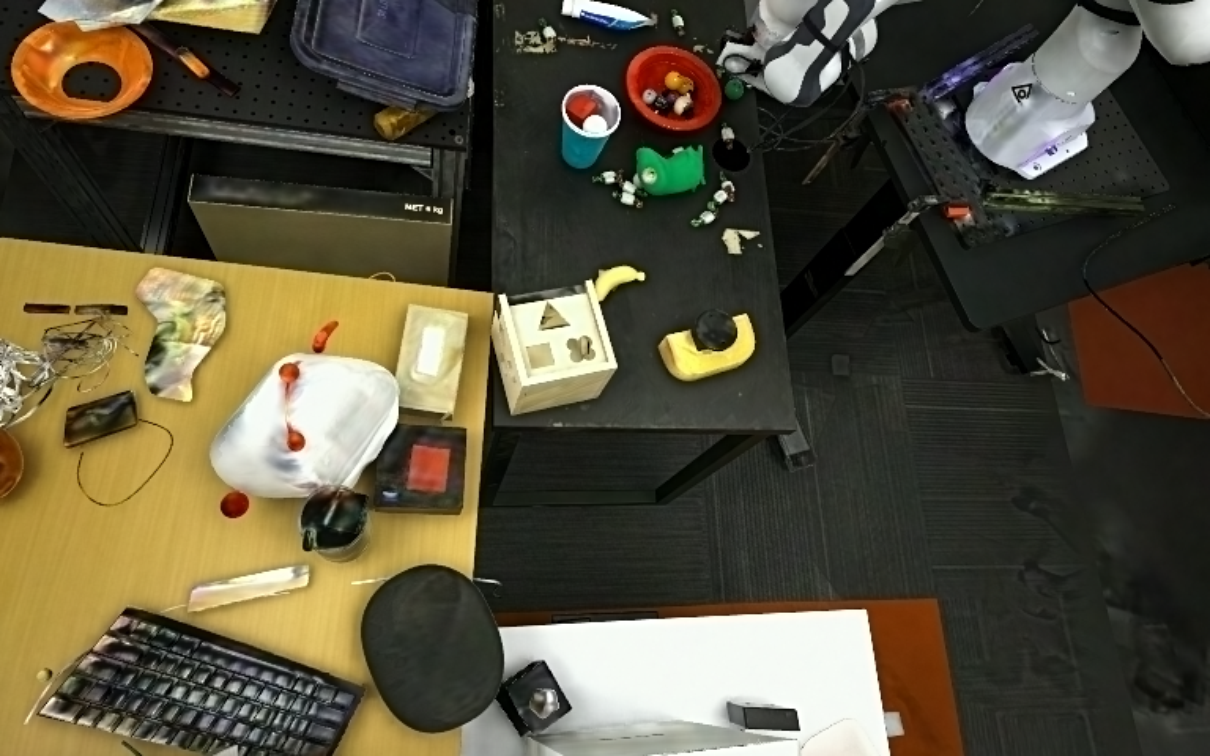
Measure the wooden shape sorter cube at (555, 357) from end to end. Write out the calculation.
Physical size ≈ 18.2 cm
Opposite edges: (541, 291), (565, 404)
Apparent size = √((565 - 541)² + (404 - 291)²) = 116 px
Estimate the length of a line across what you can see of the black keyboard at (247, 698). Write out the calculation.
Physical size ≈ 32.2 cm
Opposite edges: (81, 660), (349, 722)
Apparent size = √((349 - 81)² + (722 - 660)²) = 275 px
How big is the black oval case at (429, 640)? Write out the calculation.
Physical size ≈ 20.6 cm
Opposite edges: (400, 572), (465, 724)
Apparent size = √((465 - 400)² + (724 - 572)²) = 165 px
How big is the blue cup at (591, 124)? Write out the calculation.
Physical size ≈ 13.1 cm
Opposite edges: (591, 85), (591, 165)
Apparent size = 165 - 85 = 80 px
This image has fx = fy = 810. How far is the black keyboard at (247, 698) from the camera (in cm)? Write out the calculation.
Distance = focal length × physical size / apparent size = 810 × 32.2 / 275 = 94.8 cm
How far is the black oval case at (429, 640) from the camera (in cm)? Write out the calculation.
Distance = focal length × physical size / apparent size = 810 × 20.6 / 165 = 101.1 cm
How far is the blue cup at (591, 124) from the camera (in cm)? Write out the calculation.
Distance = focal length × physical size / apparent size = 810 × 13.1 / 80 = 132.6 cm
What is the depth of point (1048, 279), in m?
1.301
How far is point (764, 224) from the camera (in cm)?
144.7
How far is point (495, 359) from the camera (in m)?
1.254
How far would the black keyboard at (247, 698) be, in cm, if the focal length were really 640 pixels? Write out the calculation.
Distance = focal length × physical size / apparent size = 640 × 32.2 / 275 = 74.9 cm
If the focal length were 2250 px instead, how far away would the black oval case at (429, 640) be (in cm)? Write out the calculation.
Distance = focal length × physical size / apparent size = 2250 × 20.6 / 165 = 280.9 cm
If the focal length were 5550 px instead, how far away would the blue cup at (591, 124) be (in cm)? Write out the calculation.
Distance = focal length × physical size / apparent size = 5550 × 13.1 / 80 = 908.8 cm
